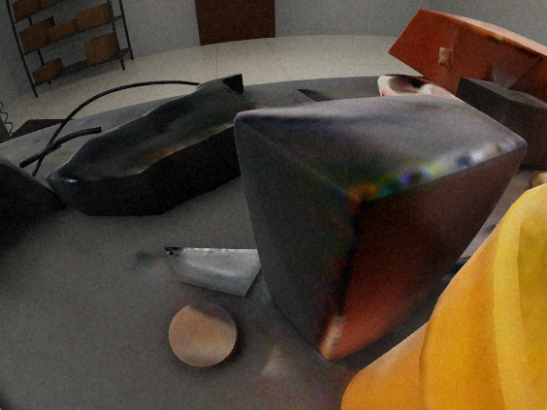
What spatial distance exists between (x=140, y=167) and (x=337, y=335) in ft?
0.535

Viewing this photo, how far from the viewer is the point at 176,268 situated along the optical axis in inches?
7.05

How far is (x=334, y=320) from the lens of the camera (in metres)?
0.088

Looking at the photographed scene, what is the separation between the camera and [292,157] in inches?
2.29

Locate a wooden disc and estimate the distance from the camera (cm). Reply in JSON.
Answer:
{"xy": [211, 328], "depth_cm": 14.6}

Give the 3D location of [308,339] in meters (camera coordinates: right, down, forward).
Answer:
(0.017, 0.071, 0.134)

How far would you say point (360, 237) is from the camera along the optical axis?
0.179 feet

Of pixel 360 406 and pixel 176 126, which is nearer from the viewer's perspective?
pixel 360 406

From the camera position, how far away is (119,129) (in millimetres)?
225

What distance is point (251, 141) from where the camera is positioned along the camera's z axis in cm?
6.8

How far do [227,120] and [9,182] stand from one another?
207 mm

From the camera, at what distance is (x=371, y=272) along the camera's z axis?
0.068m

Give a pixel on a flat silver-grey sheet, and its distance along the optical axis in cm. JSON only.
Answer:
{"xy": [205, 263], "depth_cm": 18.2}

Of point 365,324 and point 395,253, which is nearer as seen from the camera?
point 395,253

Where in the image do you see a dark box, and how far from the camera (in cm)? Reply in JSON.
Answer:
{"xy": [365, 252], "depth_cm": 5.9}

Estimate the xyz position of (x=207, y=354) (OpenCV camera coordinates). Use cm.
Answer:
(-3.7, 8.2, 13.6)

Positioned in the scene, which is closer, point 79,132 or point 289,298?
point 289,298

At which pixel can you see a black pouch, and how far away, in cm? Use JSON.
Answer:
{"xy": [175, 156], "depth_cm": 19.2}

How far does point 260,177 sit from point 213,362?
11.3 cm

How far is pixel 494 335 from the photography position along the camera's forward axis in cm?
2.3

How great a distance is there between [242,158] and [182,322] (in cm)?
11.7
